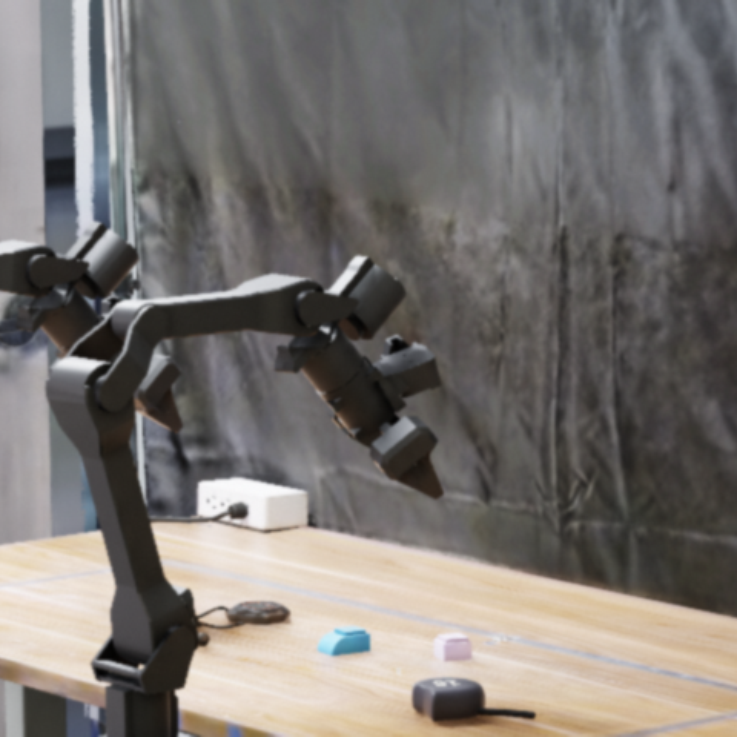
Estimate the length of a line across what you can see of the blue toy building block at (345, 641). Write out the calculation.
True span ~ 5.4 cm
Opposite edges: (319, 641), (369, 641)
Span in pixels = 369 - 319 = 50 px
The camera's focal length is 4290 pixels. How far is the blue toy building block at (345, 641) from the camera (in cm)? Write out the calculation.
Depth = focal length * true span / span in pixels = 4290 * 5.4 / 50 = 463.3 cm
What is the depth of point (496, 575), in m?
5.023
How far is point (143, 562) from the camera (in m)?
4.144
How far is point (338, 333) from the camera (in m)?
4.255
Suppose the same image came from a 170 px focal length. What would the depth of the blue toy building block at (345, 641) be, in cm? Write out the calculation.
Depth = focal length * true span / span in pixels = 170 * 5.4 / 50 = 18.4 cm
